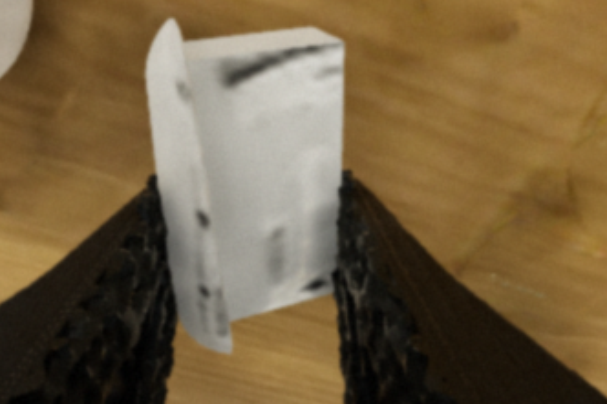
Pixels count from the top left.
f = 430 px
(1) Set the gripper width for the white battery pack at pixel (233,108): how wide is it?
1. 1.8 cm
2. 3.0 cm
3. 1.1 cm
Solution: 2
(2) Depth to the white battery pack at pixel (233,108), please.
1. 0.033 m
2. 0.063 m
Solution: 2
